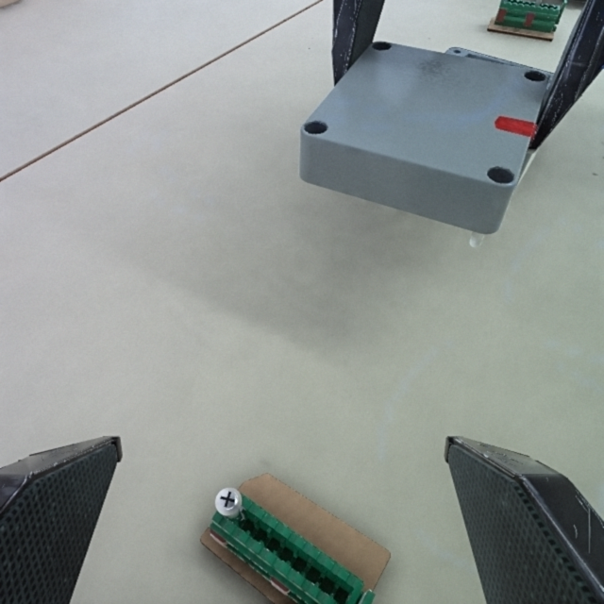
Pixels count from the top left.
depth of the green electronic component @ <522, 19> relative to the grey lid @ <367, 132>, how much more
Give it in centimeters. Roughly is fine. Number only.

22

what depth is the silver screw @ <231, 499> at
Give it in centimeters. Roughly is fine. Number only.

13

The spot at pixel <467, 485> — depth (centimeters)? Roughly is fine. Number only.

9

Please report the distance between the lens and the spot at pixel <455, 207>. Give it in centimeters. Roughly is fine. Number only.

15

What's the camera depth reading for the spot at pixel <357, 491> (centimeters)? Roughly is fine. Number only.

16

